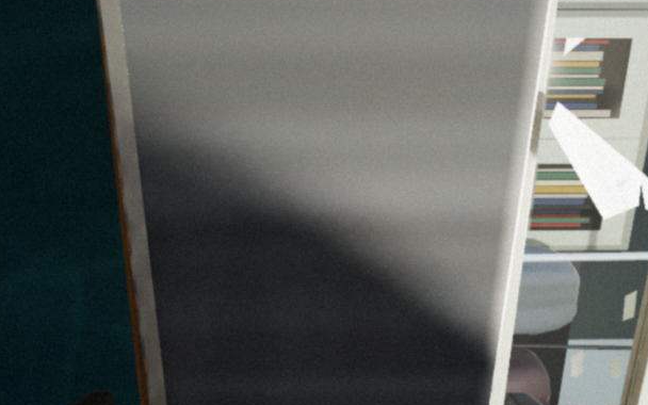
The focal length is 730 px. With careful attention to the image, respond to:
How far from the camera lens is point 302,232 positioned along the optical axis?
0.141 feet

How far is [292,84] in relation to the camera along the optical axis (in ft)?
0.128

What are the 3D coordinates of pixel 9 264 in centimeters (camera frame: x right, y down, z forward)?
(-35.6, 7.1, 81.8)

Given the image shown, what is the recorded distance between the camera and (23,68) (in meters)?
0.733

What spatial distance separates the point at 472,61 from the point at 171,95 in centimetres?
1.6

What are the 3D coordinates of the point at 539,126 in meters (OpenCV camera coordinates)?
(0.229, -0.081, 0.779)

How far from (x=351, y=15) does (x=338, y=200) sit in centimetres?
1.1

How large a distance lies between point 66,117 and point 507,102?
770 mm

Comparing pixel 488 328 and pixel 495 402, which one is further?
pixel 495 402

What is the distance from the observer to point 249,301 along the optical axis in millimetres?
45

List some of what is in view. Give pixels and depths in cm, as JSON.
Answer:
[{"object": "white paper sheet", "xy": [601, 163], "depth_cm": 77.9}]

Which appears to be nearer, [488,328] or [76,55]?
[488,328]

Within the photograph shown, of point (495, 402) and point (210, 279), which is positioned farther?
point (495, 402)

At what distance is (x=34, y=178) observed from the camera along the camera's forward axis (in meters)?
0.779

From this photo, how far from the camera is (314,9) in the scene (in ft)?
0.122

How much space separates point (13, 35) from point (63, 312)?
1.047 ft

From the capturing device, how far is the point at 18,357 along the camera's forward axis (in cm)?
86.7

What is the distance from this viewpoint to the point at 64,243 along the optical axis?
2.658 ft
